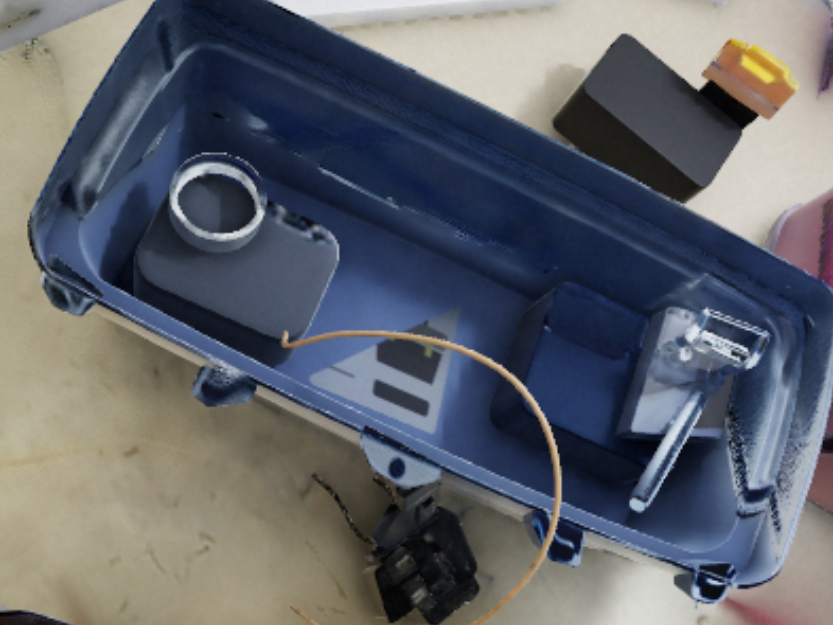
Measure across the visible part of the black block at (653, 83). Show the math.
True size ~ 10.6 cm
Edges: (610, 46), (733, 150)
Apparent size = sqrt((733 - 610)**2 + (150 - 46)**2) = 161 px
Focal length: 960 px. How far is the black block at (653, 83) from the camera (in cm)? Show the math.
Distance = focal length * true size / apparent size = 960 * 10.6 / 161 = 63.2 cm
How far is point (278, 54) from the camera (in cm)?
49.6
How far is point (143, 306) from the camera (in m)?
0.444
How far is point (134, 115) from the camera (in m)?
0.465
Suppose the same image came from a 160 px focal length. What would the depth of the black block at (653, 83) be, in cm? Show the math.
Distance = focal length * true size / apparent size = 160 * 10.6 / 161 = 10.5 cm
